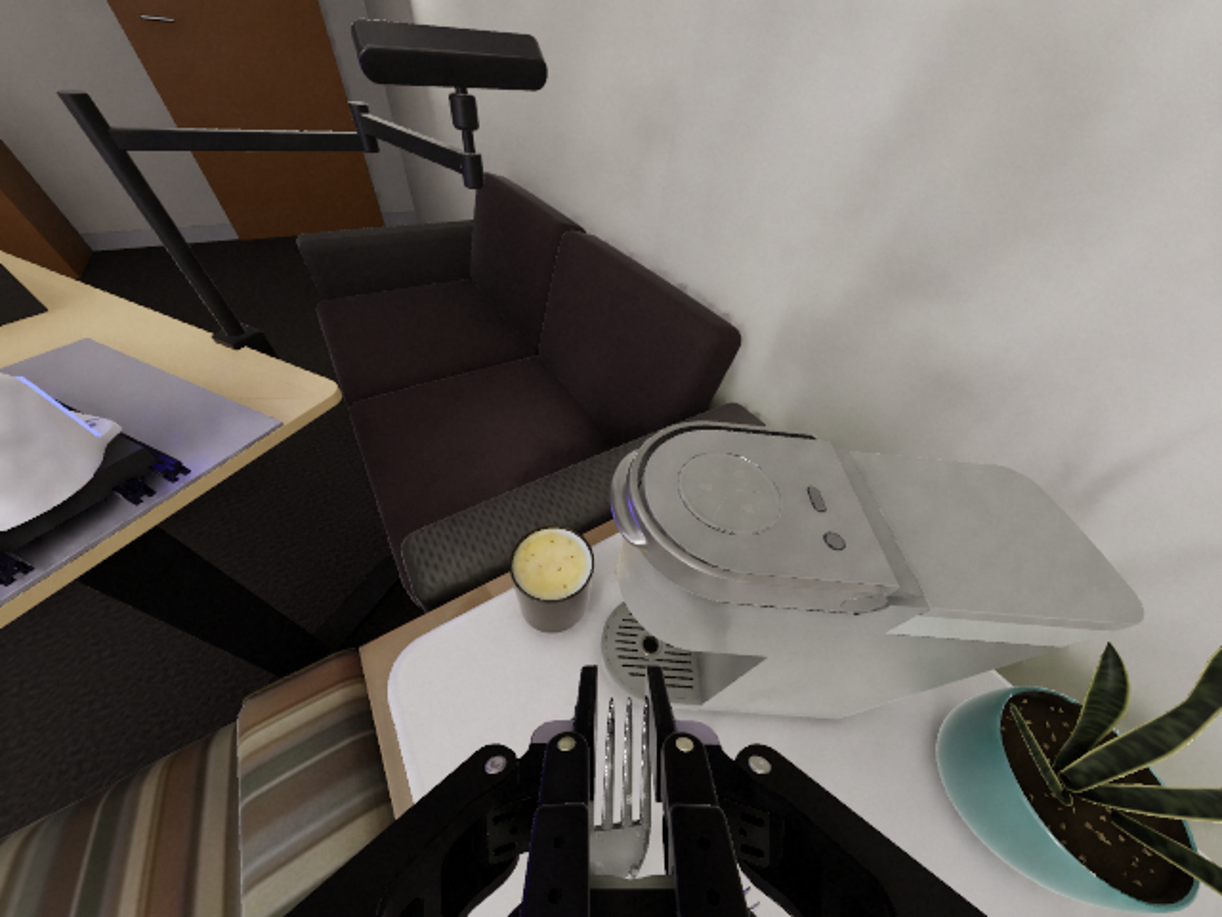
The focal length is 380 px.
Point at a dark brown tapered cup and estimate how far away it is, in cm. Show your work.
Pixel: (547, 566)
Edge pixels: (551, 525), (551, 633)
Apparent size = 633 − 525 = 108 px
True size ≈ 12.0 cm
Depth = focal length × true size ÷ apparent size = 380 × 12.0 ÷ 108 = 42.2 cm
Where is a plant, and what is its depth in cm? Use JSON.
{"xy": [1049, 774], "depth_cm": 29.8}
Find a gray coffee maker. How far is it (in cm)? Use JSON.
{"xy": [697, 528], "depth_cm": 19.9}
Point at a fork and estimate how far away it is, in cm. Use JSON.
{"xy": [629, 854], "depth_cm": 13.3}
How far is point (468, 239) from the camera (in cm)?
153.4
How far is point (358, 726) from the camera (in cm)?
42.5
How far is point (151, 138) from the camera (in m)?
0.461
